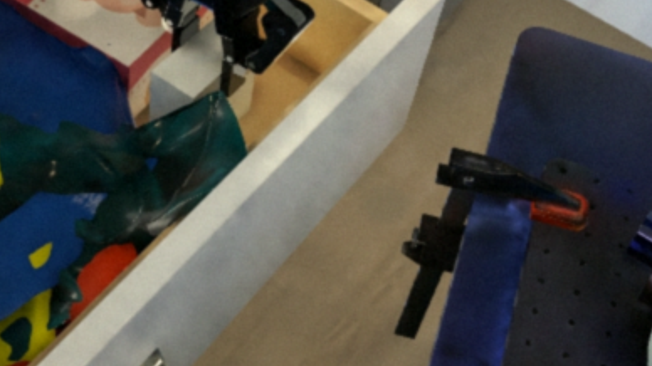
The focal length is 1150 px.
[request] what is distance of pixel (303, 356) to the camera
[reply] 62.0 in
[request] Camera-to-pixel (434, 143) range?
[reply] 72.0 in
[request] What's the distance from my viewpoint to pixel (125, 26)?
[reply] 31.9 in
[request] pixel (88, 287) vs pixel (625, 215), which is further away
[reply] pixel (625, 215)
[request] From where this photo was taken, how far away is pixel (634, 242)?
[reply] 31.5 in
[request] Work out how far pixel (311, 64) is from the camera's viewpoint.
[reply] 35.4 in
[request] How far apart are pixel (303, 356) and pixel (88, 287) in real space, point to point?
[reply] 36.3 in
